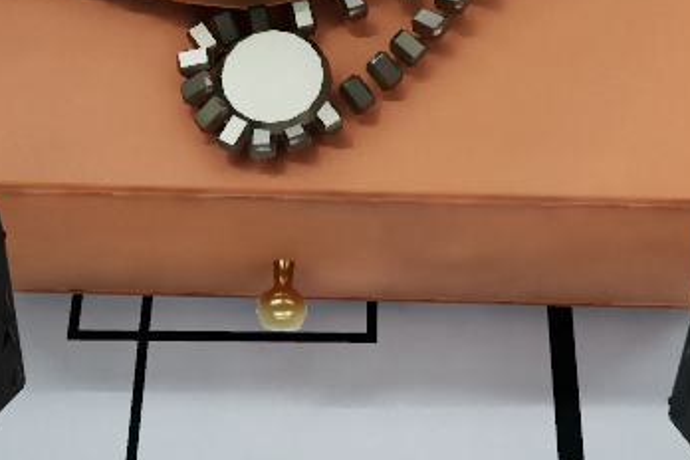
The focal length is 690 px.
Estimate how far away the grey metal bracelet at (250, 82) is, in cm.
15.3
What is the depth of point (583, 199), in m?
0.15
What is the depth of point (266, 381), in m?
0.22
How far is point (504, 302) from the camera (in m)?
0.22
